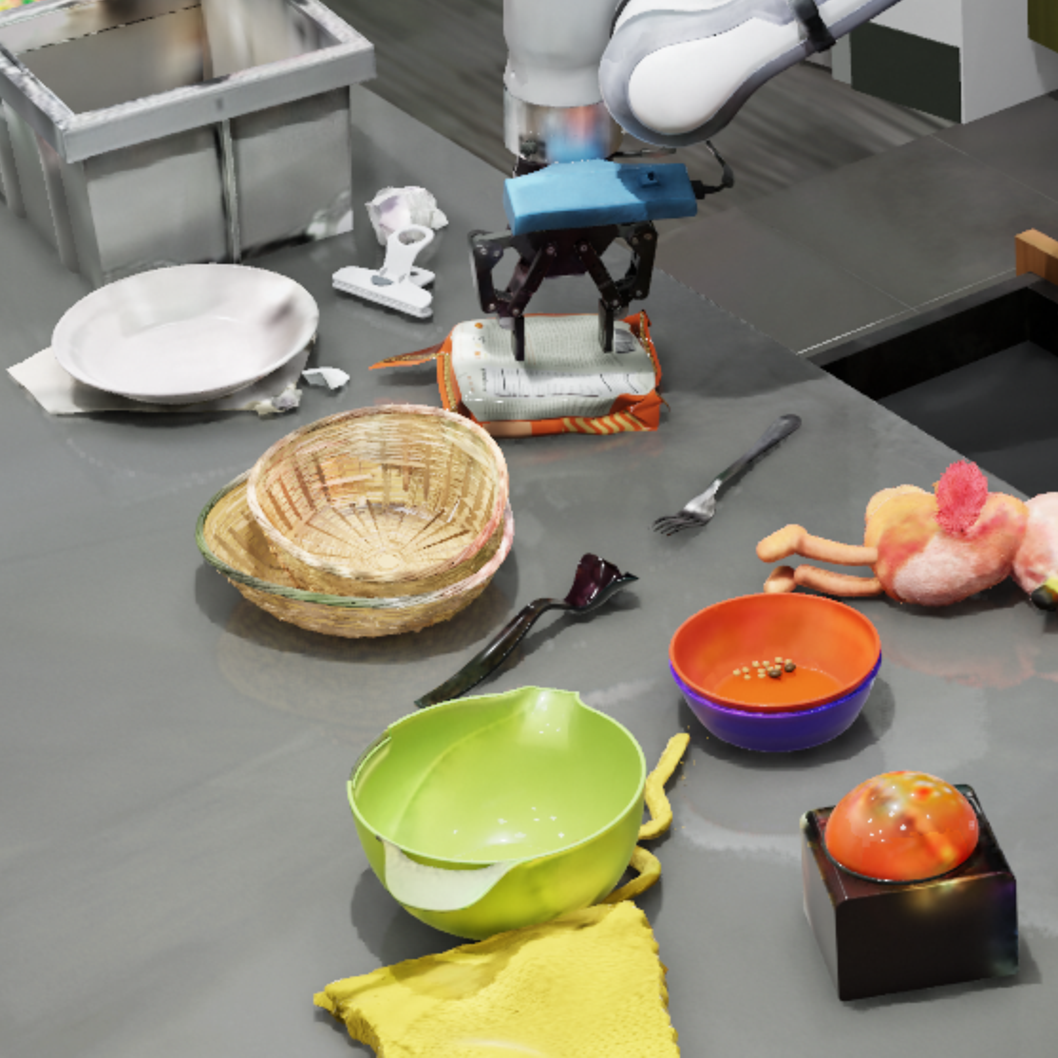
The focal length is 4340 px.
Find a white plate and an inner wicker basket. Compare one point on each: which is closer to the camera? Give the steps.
White plate: at (101, 337), depth ≈ 343.2 cm
Inner wicker basket: at (411, 561), depth ≈ 309.1 cm
Compare the depths: 309.1 < 343.2
Closer to the camera: inner wicker basket
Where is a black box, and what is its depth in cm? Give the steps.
Pixel: (950, 899)
Opposite edges: (890, 773), (925, 988)
Apparent size = sqrt((925 - 890)^2 + (988 - 773)^2) = 218 px
Real size ≈ 13.3 cm
Depth = focal length * real size / apparent size = 4340 * 13.3 / 218 = 264.8 cm
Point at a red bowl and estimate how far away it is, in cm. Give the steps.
Pixel: (848, 641)
Opposite edges: (669, 653), (878, 653)
Apparent size = 878 - 669 = 209 px
Real size ≈ 13.8 cm
Depth = focal length * real size / apparent size = 4340 * 13.8 / 209 = 286.6 cm
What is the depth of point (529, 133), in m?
3.156
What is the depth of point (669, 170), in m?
3.135
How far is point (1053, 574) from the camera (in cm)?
293.2
